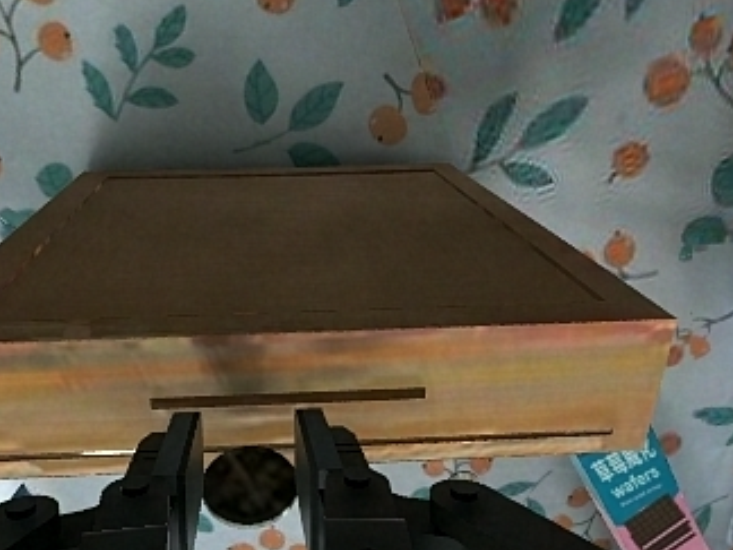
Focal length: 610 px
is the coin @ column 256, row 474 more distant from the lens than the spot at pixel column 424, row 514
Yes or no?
Yes

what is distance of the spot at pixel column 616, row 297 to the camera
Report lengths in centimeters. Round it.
20 cm

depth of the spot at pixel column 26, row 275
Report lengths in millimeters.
201 mm

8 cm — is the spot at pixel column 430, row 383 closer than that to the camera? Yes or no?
No

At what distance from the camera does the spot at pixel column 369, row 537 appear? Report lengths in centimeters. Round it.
9 cm

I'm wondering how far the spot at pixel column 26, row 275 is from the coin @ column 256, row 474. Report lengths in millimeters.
113 mm

